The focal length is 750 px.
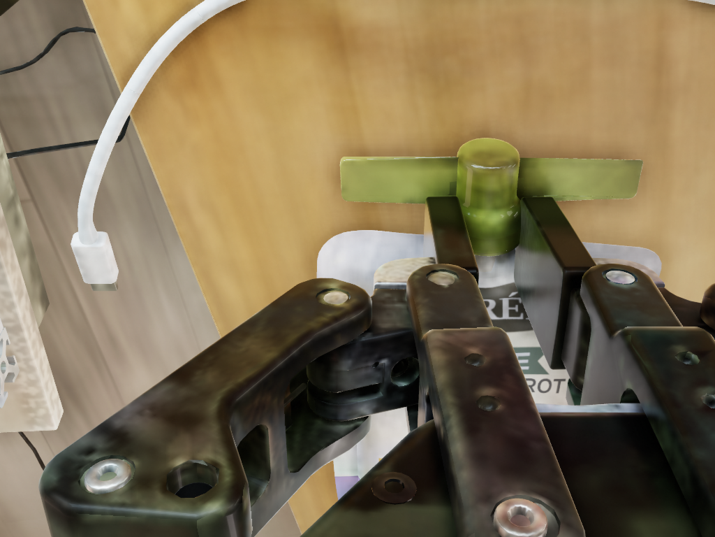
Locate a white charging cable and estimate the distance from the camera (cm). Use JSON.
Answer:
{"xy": [88, 260], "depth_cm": 19.1}

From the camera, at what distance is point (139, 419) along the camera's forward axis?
3.69 inches

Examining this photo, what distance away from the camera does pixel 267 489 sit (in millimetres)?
110

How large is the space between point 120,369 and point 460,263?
138.6 cm

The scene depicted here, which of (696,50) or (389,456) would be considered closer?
(389,456)

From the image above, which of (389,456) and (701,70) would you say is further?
(701,70)

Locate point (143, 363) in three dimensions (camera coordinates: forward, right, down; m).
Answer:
(1.422, -0.405, 0.180)

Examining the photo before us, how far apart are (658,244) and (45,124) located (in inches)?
43.99

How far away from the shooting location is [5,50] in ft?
3.555

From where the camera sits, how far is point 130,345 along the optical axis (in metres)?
1.396

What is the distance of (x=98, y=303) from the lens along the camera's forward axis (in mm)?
1340

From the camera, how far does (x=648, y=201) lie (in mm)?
196

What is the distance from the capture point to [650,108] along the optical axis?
18.2 cm

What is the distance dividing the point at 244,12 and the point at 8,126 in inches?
44.04

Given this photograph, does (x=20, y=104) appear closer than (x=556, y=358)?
No

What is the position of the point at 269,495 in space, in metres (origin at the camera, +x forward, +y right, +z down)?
(0.111, -0.013, 0.033)

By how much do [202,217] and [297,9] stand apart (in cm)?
5.8

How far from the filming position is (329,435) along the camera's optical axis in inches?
4.89
